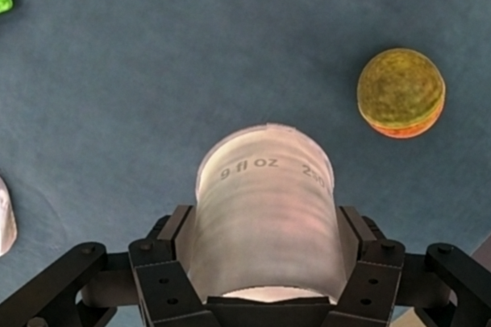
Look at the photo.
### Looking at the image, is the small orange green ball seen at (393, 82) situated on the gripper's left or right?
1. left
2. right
2. right

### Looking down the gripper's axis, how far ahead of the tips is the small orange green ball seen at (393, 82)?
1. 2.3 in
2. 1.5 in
2. 1.5 in

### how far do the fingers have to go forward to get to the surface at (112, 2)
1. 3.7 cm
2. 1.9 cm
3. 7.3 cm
3. 7.3 cm

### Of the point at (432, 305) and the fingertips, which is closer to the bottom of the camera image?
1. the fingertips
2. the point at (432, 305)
2. the point at (432, 305)

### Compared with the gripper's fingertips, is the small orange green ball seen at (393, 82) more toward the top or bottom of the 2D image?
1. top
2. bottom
1. top

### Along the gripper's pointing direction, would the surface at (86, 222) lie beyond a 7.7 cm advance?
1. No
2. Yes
2. Yes

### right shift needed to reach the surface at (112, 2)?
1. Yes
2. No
2. No

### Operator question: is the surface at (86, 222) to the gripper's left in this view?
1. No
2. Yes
2. Yes

